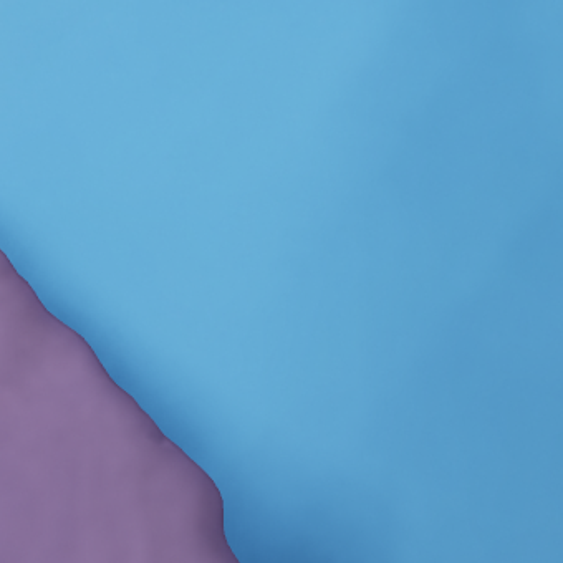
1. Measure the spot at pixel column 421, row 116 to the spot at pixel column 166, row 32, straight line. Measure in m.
0.052 metres
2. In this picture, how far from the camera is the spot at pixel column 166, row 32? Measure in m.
0.989 metres
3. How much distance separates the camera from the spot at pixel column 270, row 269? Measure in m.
0.971 metres
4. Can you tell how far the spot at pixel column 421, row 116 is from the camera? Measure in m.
0.984 metres
